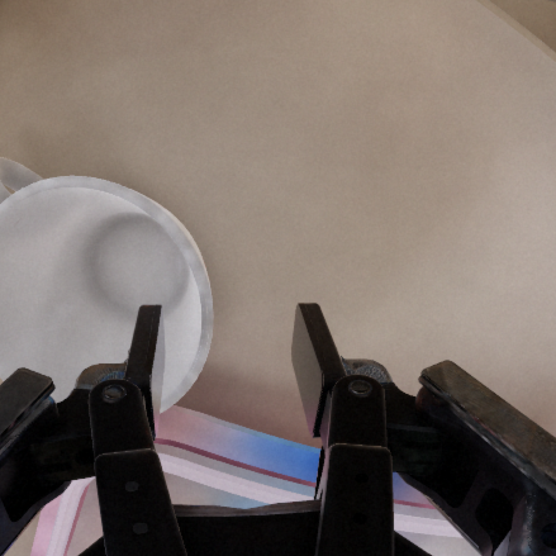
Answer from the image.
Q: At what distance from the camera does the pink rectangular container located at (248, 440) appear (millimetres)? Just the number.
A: 215
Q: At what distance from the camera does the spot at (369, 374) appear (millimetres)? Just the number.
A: 124
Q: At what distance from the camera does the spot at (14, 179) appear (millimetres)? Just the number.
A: 184
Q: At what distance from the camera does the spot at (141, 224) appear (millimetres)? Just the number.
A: 226
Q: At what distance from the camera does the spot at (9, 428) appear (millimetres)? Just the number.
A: 84
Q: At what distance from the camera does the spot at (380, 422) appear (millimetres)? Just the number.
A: 101
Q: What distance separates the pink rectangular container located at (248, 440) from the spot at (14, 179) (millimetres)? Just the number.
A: 153
